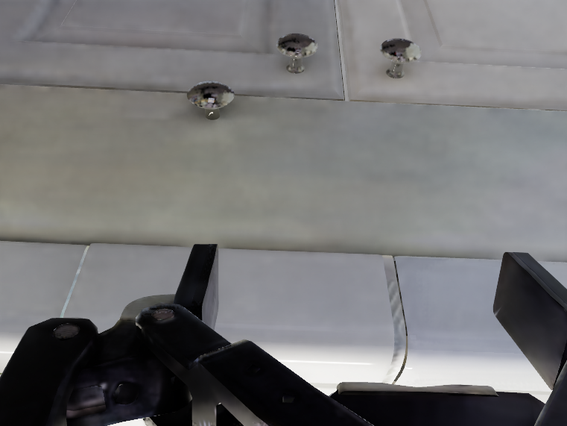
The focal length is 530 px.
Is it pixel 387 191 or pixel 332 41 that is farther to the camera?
pixel 332 41

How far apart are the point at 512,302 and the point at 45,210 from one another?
254mm

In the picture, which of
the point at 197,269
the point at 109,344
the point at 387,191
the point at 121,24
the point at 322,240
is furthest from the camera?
the point at 121,24

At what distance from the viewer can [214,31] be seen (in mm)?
455

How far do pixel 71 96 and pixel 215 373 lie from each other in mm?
334

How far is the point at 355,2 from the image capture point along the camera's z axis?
0.503m

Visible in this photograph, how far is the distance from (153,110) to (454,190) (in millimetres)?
206

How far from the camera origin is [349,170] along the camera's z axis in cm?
33.7

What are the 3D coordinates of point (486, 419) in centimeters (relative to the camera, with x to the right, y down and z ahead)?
(3.5, 3.5, 9.1)

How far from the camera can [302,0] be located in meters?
0.502

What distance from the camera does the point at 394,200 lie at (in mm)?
322

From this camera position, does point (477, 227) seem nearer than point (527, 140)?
Yes

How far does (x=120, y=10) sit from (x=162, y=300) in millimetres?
413

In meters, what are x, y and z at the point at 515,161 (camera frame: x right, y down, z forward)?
(0.152, -0.034, 0.349)

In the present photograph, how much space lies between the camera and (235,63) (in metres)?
0.423

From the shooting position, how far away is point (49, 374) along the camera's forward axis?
3.68 inches

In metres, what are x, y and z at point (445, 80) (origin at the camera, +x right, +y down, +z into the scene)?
(0.127, -0.104, 0.419)

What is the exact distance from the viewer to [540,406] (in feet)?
0.314

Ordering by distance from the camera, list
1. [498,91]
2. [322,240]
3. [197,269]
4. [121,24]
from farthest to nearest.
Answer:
[121,24] > [498,91] > [322,240] > [197,269]

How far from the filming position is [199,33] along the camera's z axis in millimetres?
454

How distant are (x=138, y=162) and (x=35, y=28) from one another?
0.214m

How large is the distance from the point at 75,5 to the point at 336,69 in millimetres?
242

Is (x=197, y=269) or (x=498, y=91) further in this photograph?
(x=498, y=91)
